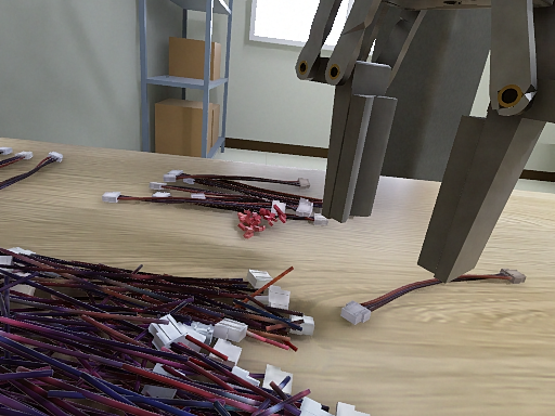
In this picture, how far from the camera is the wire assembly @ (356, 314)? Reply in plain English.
Seen from the camera, the wire assembly @ (356, 314) lies at a depth of 154 mm.
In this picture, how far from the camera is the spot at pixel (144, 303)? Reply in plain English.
Seen from the camera, the spot at pixel (144, 303) lies at a depth of 135 mm.
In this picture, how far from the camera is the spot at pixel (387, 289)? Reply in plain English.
Seen from the camera, the spot at pixel (387, 289) lies at a depth of 182 mm.
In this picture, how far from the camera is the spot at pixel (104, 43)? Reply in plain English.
Seen from the camera, the spot at pixel (104, 43) lies at a depth of 1661 mm.
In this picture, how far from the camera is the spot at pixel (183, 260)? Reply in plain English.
Seen from the camera, the spot at pixel (183, 260) lies at a depth of 186 mm.
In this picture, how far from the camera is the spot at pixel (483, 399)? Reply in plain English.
Seen from the camera, the spot at pixel (483, 399) lies at a depth of 125 mm.
